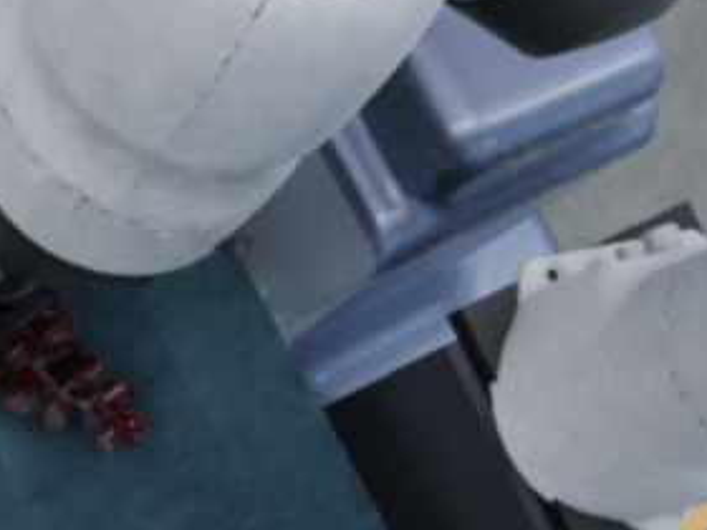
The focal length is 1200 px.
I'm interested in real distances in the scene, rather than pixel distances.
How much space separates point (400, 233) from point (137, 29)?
52.9 cm

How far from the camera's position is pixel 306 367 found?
1.132 meters

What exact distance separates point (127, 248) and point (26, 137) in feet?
0.145

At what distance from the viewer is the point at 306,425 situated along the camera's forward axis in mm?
652

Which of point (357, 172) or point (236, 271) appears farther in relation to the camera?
point (357, 172)

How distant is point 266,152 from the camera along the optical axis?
285 millimetres

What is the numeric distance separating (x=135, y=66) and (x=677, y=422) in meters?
0.406

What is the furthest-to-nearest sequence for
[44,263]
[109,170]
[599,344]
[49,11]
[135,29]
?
[599,344]
[44,263]
[109,170]
[49,11]
[135,29]

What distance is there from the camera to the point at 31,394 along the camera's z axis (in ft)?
1.846

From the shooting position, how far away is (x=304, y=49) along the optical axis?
9.57 inches

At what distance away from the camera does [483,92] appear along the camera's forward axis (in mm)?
733

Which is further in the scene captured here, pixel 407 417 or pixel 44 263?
pixel 407 417

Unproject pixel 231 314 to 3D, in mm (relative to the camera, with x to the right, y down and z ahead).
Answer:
(-65, 27, 654)

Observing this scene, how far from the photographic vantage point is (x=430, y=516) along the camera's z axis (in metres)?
0.792

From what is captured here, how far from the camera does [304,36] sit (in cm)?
23.9

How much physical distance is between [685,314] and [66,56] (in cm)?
37.7

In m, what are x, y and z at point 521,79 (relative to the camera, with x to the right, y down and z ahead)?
(0.104, -0.113, 0.748)

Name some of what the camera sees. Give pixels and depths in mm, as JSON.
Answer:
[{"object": "dark red grapes", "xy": [29, 392], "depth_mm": 562}]
